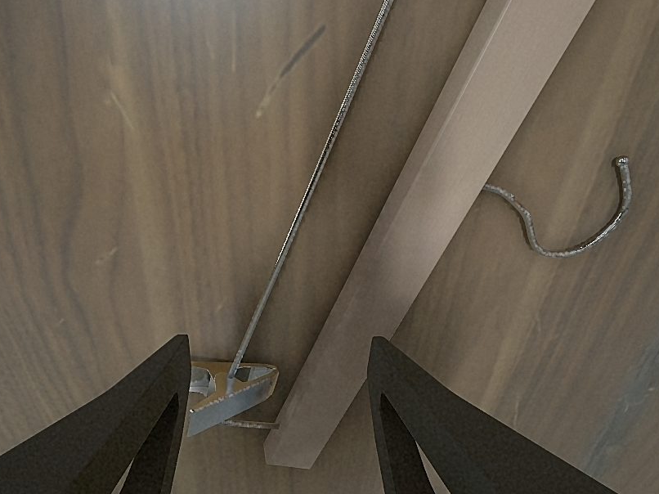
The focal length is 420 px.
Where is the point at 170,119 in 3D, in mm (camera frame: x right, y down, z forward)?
(-58, -47, 150)

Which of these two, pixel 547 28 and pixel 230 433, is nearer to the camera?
pixel 547 28

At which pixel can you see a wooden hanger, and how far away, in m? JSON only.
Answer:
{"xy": [478, 83], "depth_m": 0.143}

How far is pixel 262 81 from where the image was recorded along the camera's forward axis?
148 mm

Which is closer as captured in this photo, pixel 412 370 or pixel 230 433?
pixel 412 370

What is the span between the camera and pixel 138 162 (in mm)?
156

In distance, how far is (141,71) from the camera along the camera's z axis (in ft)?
0.464

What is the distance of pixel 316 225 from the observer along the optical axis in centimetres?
17.8

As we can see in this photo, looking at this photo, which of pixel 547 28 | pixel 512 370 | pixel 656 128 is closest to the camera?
pixel 547 28

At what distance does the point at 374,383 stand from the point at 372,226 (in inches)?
3.30

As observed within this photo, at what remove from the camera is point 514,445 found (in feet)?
0.215

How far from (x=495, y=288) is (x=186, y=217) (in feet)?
0.475

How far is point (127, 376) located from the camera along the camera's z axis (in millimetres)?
80

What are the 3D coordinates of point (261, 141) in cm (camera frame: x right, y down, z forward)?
(-2.6, -4.0, 15.8)

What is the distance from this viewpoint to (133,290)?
184 millimetres

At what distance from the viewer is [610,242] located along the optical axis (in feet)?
0.651

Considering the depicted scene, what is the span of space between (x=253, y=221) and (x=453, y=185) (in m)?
0.080

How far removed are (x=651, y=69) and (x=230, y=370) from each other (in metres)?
0.207
